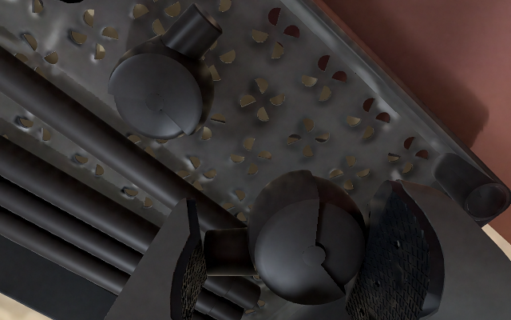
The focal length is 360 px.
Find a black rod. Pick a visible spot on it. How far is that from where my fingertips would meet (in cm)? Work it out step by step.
Where the fingertips would meet: pixel (280, 200), depth ≈ 11.2 cm
Black rod: pixel (28, 171), depth ≈ 14.5 cm
Forward = object depth − fingertip depth = 14.5 − 11.2 = 3.3 cm
Right of the fingertips ≈ -10.0 cm
Down from the fingertips ≈ -0.8 cm
Distance = √(forward² + right² + down²) = √(3.3² + (-10.0)² + (-0.8)²) = 10.6 cm
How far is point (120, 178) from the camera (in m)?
0.160
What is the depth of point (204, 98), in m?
0.120
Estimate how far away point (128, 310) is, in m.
0.078
